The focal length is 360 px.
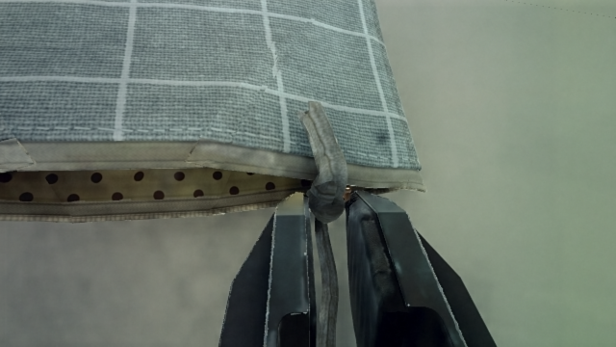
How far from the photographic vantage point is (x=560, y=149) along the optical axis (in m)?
0.17

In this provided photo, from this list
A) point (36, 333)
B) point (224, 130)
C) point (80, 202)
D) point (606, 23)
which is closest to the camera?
point (224, 130)

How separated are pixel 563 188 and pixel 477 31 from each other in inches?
4.02

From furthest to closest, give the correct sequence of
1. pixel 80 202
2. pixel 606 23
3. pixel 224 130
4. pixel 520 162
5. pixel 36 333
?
pixel 606 23 → pixel 520 162 → pixel 36 333 → pixel 80 202 → pixel 224 130

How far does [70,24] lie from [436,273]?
118 millimetres

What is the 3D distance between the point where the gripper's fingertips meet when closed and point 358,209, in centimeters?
2.4

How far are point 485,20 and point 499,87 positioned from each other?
2.00 inches

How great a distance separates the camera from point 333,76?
119mm

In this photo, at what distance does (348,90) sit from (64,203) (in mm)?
98

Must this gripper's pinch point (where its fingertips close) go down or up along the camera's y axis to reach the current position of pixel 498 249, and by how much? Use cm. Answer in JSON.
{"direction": "down", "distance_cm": 2.2}

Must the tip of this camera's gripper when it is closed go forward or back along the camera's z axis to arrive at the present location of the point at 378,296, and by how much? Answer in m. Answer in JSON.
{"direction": "back", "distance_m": 0.049}

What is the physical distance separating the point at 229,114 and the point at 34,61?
53 millimetres

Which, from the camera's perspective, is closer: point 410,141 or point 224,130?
point 224,130

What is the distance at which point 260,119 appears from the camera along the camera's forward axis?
0.10 m

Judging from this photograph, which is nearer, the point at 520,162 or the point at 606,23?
the point at 520,162

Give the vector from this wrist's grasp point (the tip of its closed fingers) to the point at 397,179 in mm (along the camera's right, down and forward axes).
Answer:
(23, -7, 9)

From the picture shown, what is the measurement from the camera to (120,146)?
8.5cm

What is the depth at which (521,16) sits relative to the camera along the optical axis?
211mm

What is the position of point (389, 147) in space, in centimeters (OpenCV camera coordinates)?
(2.6, -0.8, 11.5)

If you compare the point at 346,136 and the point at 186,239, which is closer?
the point at 346,136

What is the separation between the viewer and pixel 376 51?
0.13m

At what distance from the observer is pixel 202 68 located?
4.00 inches

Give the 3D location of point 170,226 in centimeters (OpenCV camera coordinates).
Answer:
(-6.0, 2.3, 15.6)

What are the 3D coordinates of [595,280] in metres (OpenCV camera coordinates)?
(0.114, 0.042, 0.141)

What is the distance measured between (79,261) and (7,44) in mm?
91

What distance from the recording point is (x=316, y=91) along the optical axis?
0.370 ft

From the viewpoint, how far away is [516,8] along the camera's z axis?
215 mm
